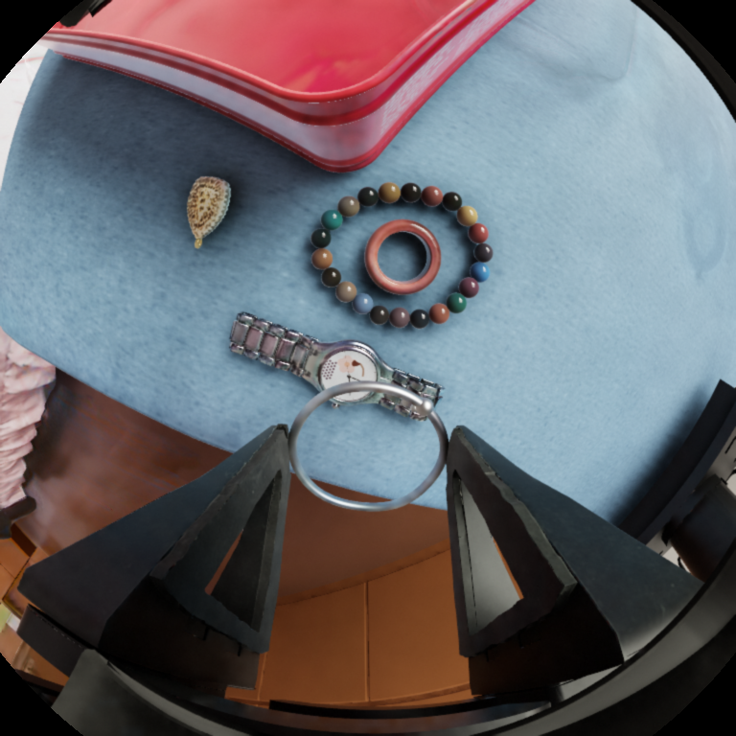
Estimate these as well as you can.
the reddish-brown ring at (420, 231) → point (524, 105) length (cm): 8
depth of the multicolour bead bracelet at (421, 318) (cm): 12
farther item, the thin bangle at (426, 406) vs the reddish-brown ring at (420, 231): reddish-brown ring
